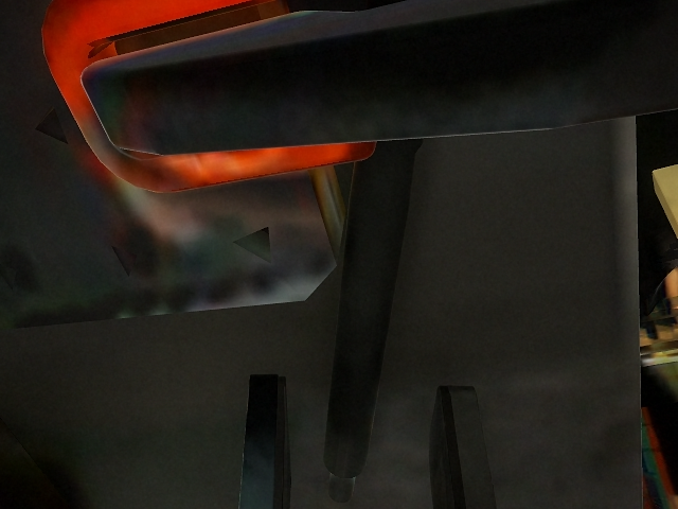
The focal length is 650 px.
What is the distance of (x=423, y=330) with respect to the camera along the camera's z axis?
0.131m

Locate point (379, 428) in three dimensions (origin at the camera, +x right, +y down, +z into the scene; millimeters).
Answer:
(9, 40, 150)

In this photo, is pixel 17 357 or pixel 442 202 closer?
pixel 442 202

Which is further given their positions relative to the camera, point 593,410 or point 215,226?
point 593,410

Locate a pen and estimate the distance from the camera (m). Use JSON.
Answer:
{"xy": [346, 448], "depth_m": 0.138}

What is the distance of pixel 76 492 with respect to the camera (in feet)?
0.617

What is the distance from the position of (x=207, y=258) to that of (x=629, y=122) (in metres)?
0.071

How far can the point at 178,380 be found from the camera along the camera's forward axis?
152 millimetres

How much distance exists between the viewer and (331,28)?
0.213 ft

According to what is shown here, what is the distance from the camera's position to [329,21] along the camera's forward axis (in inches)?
2.64

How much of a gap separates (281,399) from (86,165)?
52 millimetres

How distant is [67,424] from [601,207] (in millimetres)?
139

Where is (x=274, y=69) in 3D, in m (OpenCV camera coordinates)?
(-0.006, -0.018, 0.065)

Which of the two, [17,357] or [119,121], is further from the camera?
[17,357]

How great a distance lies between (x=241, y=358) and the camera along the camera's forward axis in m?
0.144

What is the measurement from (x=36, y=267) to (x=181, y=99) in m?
0.062

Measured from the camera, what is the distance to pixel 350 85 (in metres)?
0.063

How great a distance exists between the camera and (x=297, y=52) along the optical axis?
6.3cm
